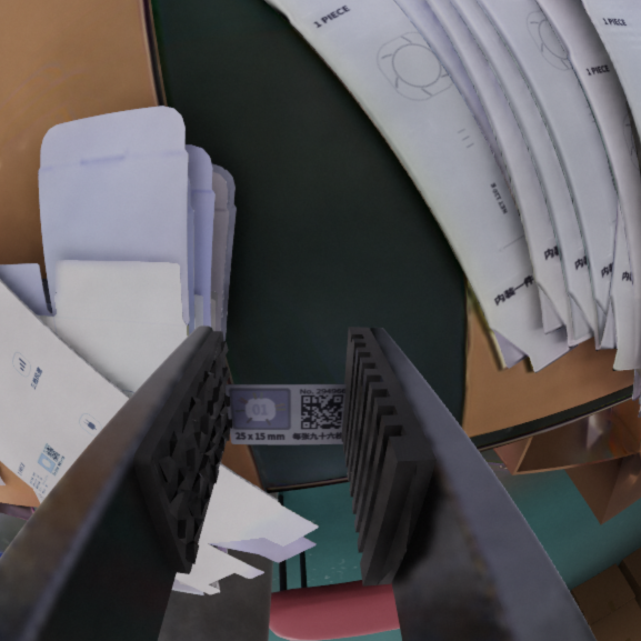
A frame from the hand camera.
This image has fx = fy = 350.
The flat white box at (88, 200) appears at a camera distance of 4 in.
The 3D distance between the small sticker at (321, 407) and the surface at (262, 579) comes to 16 in.
Going straight from the surface at (378, 506) to the flat white box at (88, 200) covers 5 in.
